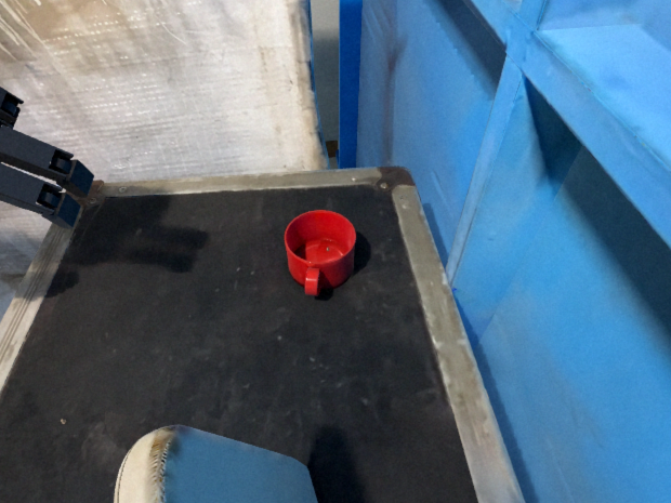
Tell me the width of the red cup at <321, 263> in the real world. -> 0.070 m
